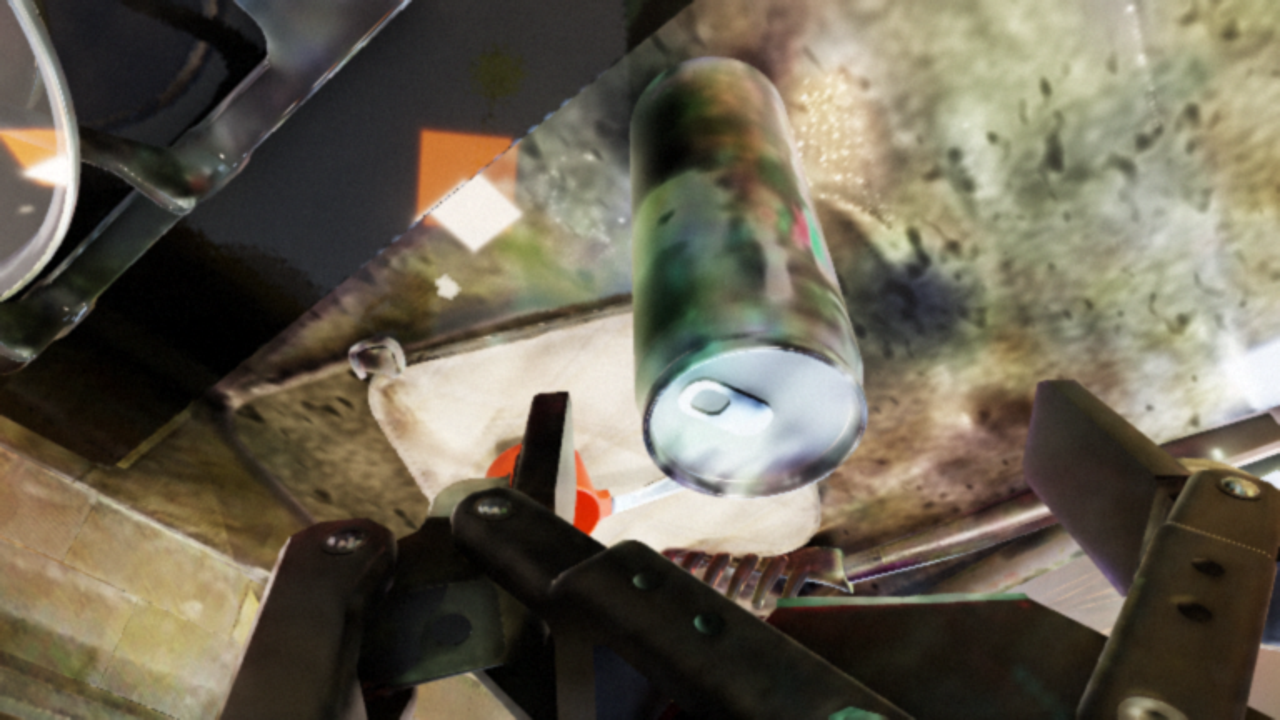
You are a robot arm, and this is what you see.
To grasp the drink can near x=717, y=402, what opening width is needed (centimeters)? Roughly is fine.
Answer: 5 centimeters
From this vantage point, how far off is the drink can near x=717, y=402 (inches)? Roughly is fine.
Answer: 8 inches
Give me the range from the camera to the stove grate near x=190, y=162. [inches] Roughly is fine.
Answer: 11 inches
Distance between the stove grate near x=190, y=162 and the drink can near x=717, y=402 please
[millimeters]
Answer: 196 millimeters
